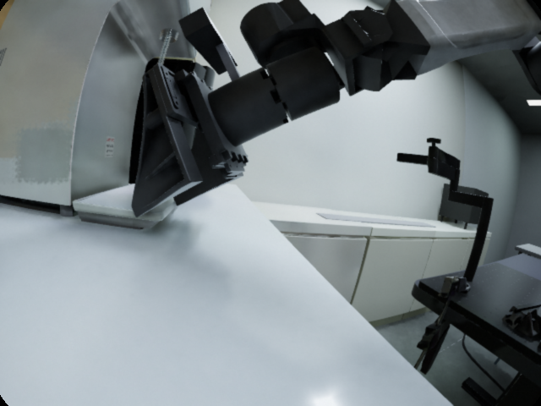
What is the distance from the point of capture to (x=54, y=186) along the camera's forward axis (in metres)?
0.165

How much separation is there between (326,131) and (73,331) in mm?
1516

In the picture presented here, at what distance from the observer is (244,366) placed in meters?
0.070

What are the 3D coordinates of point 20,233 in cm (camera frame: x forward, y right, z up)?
(11.1, -21.6, -2.7)

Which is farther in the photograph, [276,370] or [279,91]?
[279,91]

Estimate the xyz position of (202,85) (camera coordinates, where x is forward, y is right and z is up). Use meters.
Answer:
(0.173, -0.059, 0.102)

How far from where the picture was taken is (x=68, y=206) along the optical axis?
181 millimetres

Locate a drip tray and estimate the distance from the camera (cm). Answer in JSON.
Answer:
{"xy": [106, 214], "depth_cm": 17.7}

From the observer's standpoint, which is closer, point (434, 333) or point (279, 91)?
point (279, 91)

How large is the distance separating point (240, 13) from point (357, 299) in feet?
6.306

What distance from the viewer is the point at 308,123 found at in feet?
4.509

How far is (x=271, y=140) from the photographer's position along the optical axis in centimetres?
134.1

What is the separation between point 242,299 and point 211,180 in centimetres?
15.9

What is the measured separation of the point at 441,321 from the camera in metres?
0.285

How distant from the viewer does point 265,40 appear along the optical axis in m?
0.168

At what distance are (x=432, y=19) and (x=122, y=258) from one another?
30.4 cm

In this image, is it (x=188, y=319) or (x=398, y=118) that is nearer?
(x=188, y=319)

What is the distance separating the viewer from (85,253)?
125 mm
